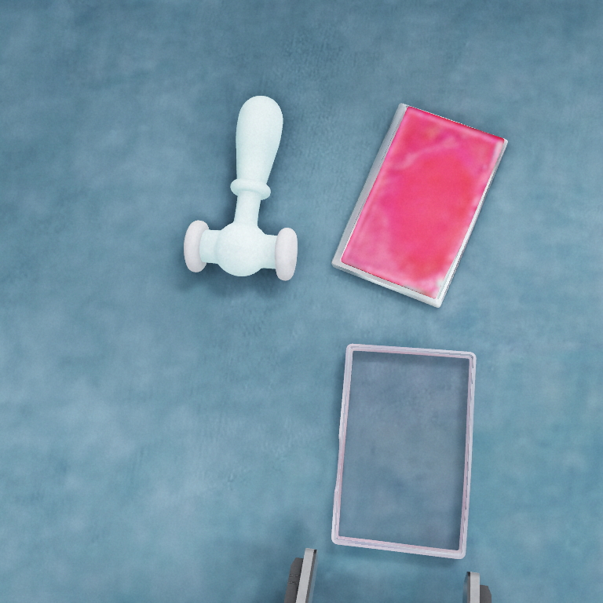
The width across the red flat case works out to 0.078 metres.
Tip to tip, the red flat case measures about 0.122 metres.
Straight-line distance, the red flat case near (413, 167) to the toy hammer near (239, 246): 0.129 metres.
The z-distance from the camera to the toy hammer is 0.476 metres.
